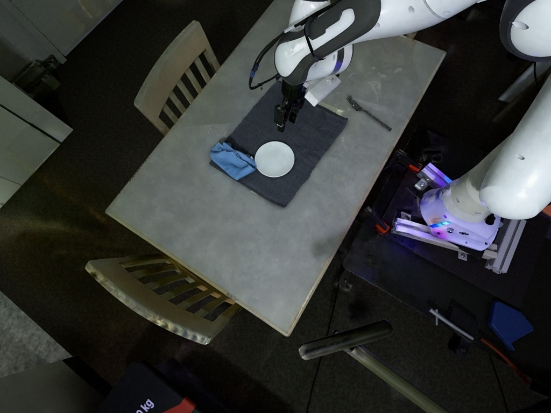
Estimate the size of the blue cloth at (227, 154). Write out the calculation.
True size: about 15.9 cm
Edge pixels: (215, 144), (249, 173)
Apparent size = sqrt((249 - 215)^2 + (173 - 144)^2) = 45 px
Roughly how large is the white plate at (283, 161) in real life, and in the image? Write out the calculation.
True size: about 13.9 cm
Edge pixels: (254, 159), (294, 159)
Apparent size = 294 - 254 = 40 px
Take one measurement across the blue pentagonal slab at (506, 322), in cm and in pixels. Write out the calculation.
True size: about 9.5 cm
Edge pixels: (495, 333), (520, 311)
Apparent size = sqrt((520 - 495)^2 + (333 - 311)^2) = 33 px
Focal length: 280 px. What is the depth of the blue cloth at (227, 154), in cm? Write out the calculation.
Distance = focal length * true size / apparent size = 280 * 15.9 / 45 = 98.9 cm
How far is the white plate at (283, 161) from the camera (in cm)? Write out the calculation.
Distance = focal length * true size / apparent size = 280 * 13.9 / 40 = 97.3 cm
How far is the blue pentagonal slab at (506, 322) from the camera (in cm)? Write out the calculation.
Distance = focal length * true size / apparent size = 280 * 9.5 / 33 = 80.6 cm
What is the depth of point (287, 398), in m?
1.410
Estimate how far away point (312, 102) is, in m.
0.700
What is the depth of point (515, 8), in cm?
29.5
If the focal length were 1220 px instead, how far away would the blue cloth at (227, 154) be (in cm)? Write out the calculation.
Distance = focal length * true size / apparent size = 1220 * 15.9 / 45 = 431.1 cm
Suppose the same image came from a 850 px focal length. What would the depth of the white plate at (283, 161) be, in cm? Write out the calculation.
Distance = focal length * true size / apparent size = 850 * 13.9 / 40 = 295.4 cm
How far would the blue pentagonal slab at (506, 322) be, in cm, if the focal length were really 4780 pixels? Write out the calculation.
Distance = focal length * true size / apparent size = 4780 * 9.5 / 33 = 1376.1 cm
